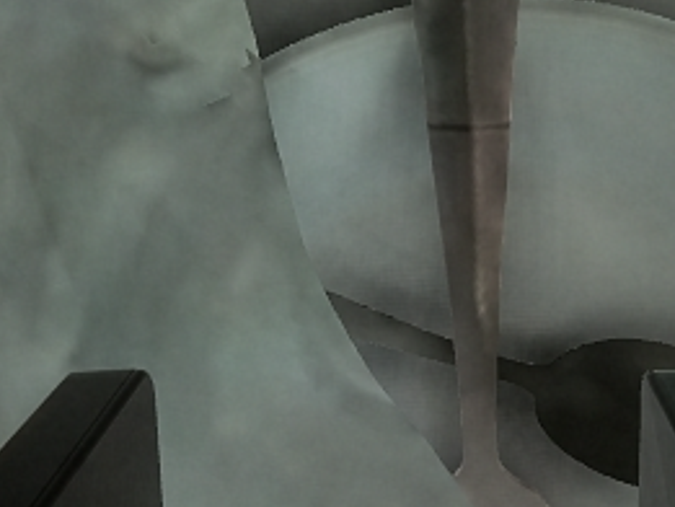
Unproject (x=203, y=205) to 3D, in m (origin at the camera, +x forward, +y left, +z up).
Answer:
(0.191, 0.021, 0.008)

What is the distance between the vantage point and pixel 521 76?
206mm

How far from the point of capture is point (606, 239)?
22.9cm

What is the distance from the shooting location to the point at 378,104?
211 millimetres

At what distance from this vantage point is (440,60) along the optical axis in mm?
197

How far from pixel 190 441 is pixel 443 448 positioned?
64 mm

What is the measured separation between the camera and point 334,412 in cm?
20.2

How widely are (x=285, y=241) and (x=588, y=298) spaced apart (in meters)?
0.08

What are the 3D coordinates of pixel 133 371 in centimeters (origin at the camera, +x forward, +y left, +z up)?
(10.7, 1.8, -1.0)

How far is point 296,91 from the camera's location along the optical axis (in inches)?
8.12

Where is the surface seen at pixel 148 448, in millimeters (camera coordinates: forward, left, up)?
(109, 17, -17)

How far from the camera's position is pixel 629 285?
23.3 centimetres

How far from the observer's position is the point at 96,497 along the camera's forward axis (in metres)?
0.09

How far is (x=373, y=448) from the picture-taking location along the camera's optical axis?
0.21 m
